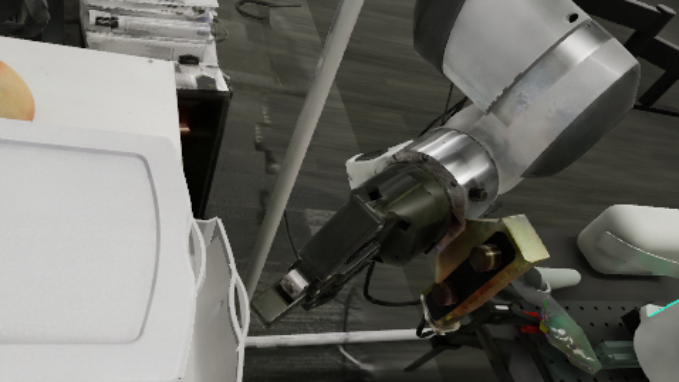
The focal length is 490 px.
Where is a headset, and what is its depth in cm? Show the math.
Location: (644, 237)
Endpoints: (648, 275), (653, 207)
Apparent size = sqrt((653 - 648)**2 + (275 - 207)**2) = 68 px
Actual size ~ 10.3 cm
Distance = focal length * actual size / apparent size = 490 * 10.3 / 68 = 74.2 cm
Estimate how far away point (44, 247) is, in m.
0.261
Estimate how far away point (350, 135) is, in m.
2.219
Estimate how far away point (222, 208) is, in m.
1.731
